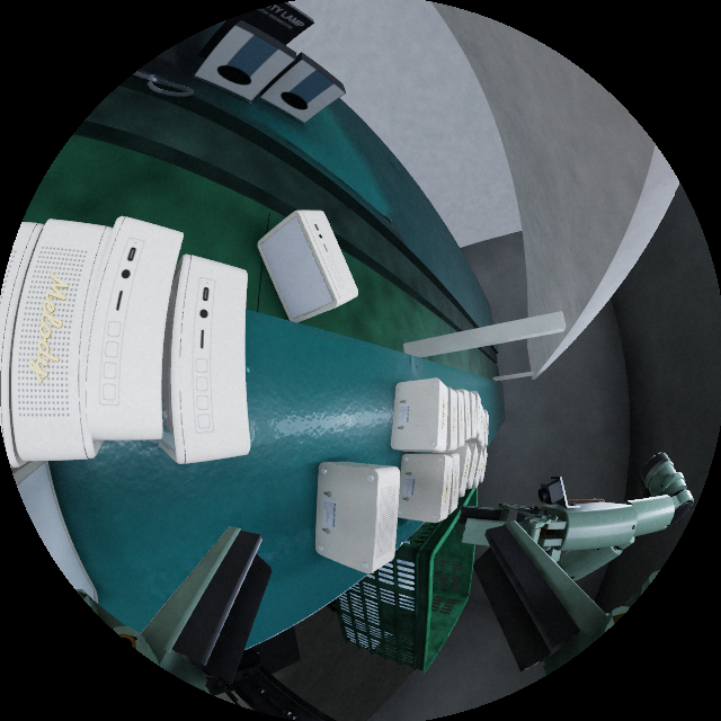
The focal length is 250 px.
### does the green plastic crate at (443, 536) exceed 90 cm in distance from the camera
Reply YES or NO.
NO.

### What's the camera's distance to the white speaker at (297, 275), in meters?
~0.319 m.

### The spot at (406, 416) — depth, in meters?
~0.483 m.

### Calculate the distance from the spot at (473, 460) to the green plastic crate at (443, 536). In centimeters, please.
~24.9 cm.

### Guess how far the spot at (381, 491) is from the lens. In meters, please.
~0.264 m.

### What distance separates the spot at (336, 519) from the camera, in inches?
~11.0 in.

